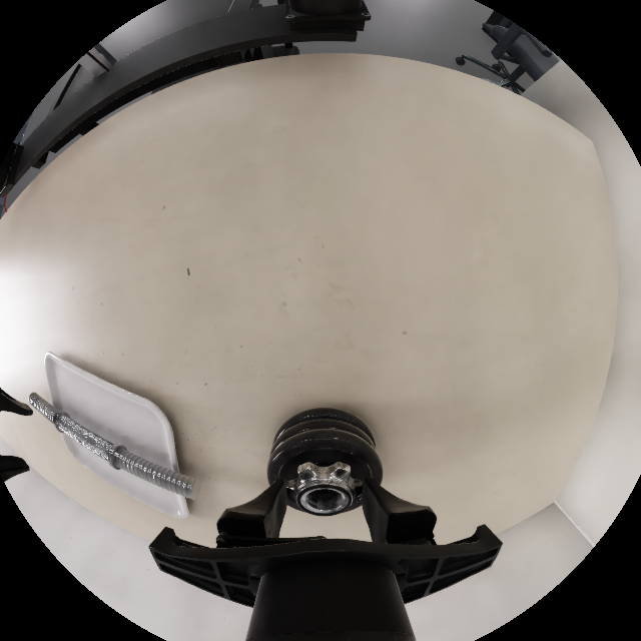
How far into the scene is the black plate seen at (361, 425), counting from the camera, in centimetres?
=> 18.8 centimetres
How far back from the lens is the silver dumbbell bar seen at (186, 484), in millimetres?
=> 181 millimetres
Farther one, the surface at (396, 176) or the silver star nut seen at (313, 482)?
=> The surface at (396, 176)
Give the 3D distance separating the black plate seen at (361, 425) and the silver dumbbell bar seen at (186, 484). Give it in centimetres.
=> 18.5 centimetres
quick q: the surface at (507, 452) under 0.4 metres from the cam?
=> Yes
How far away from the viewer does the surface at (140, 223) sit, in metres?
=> 0.177 metres
